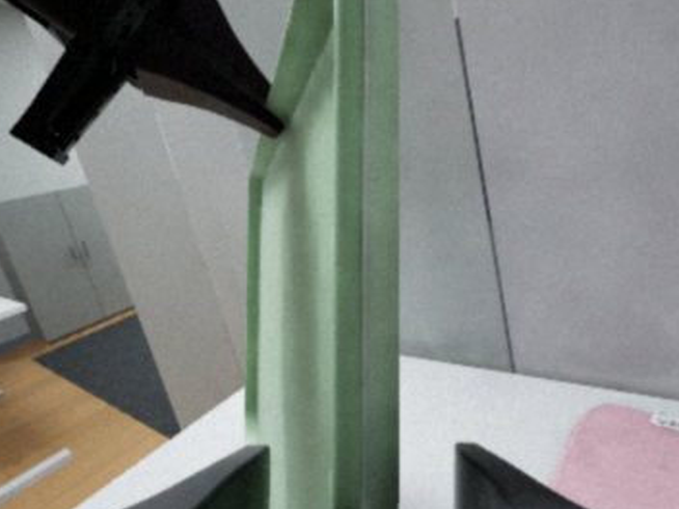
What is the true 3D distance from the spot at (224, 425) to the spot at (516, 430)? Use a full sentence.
Taking depth into account, the spot at (224, 425) and the spot at (516, 430) are 369 mm apart.
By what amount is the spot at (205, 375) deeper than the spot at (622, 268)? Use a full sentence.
How much farther the spot at (205, 375) is than the spot at (622, 268) from the camera: 872 mm.
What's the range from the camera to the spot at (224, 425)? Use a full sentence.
From the viewpoint of this photo, the spot at (224, 425) is 592 mm away.
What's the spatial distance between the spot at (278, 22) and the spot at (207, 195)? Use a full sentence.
The spot at (278, 22) and the spot at (207, 195) are 445 mm apart.
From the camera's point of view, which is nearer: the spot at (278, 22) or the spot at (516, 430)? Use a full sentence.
In this photo, of the spot at (278, 22) and the spot at (516, 430), the one closer to the camera is the spot at (516, 430).
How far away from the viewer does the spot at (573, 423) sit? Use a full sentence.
From the viewpoint of this photo, the spot at (573, 423) is 427 mm away.
